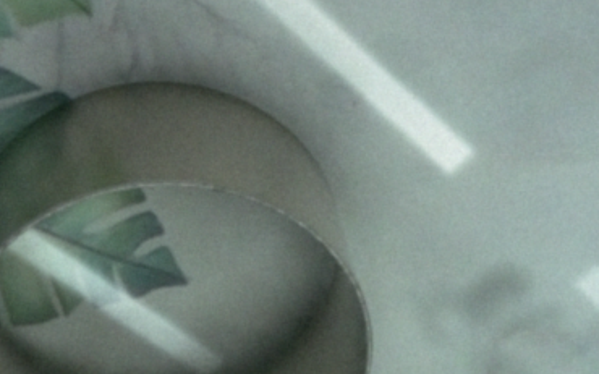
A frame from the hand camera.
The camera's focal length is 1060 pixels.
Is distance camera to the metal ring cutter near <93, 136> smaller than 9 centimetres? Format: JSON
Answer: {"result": false}
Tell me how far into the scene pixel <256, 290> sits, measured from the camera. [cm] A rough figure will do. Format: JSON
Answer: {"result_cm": 20}
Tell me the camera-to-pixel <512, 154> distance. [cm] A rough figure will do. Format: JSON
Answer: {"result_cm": 20}
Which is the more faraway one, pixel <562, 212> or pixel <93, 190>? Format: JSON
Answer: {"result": "pixel <562, 212>"}
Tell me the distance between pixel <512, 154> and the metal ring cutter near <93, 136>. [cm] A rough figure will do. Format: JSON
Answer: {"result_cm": 8}
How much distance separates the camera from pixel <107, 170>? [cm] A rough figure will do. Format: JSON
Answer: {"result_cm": 15}
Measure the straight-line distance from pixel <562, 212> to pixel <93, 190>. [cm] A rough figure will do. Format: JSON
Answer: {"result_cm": 10}
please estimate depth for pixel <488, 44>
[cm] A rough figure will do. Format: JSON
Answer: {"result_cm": 19}
